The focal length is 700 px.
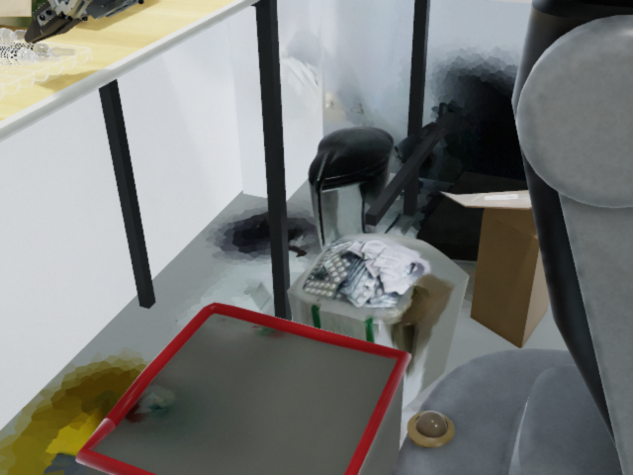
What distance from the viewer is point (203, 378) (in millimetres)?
1053

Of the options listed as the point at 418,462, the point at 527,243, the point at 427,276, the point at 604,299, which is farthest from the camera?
the point at 527,243

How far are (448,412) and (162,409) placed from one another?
403 millimetres

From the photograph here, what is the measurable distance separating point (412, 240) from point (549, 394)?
0.56 meters

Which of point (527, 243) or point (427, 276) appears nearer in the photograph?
point (427, 276)

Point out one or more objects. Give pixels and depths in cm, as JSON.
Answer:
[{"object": "clear vial", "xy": [4, 33], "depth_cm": 68.8}]

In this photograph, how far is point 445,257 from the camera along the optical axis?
1.31 m

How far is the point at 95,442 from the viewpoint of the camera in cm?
93.6

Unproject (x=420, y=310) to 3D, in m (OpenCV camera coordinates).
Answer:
(0.178, 0.124, 1.195)

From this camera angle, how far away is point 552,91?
0.51 metres

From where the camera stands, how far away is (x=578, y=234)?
591mm

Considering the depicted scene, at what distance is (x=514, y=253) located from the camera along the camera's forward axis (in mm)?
1369

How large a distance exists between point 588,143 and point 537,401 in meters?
0.44

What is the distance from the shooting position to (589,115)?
19.92 inches

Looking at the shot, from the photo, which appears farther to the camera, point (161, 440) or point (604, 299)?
point (161, 440)

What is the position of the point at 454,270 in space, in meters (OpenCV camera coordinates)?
(0.251, 0.060, 1.273)

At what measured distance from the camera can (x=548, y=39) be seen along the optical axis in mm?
554

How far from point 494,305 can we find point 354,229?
1.296ft
